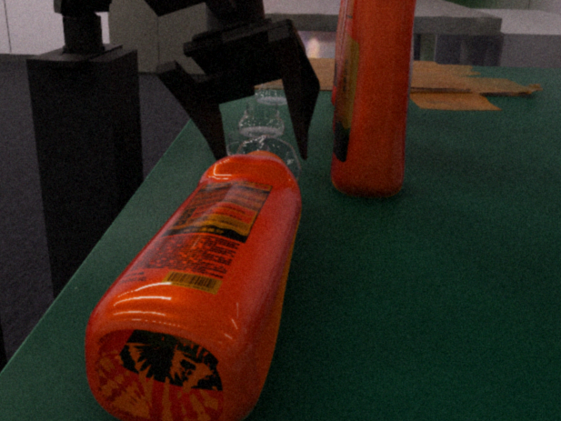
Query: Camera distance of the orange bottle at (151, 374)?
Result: Around 0.25 meters
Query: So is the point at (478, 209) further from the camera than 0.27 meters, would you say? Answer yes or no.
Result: Yes
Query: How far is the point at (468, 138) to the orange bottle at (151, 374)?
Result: Around 0.60 meters
